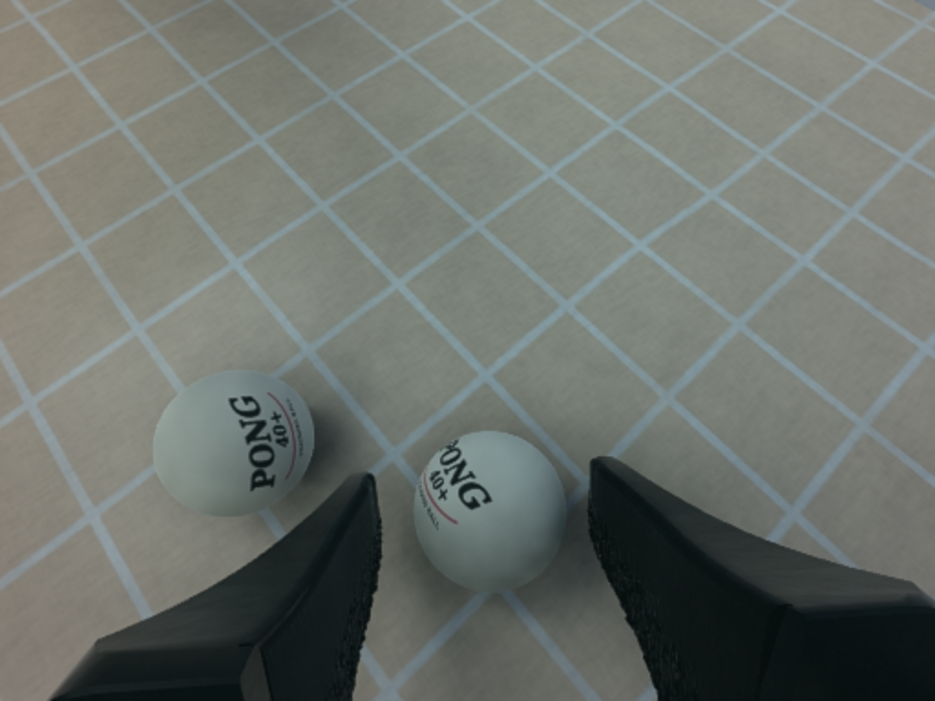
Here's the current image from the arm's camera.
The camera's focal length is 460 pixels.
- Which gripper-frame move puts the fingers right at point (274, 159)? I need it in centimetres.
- 8.2 centimeters to the left, 9.4 centimeters up and 10.4 centimeters forward
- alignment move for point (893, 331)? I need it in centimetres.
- 14.9 centimeters to the right and 3.2 centimeters up
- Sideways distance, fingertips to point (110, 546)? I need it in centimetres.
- 11.1 centimeters to the left
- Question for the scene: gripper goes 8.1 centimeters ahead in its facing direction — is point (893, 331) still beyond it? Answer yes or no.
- No
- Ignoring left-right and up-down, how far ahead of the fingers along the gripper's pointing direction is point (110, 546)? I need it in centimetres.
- 1.2 centimeters
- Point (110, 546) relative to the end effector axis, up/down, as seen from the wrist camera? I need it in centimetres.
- 2.3 centimeters down
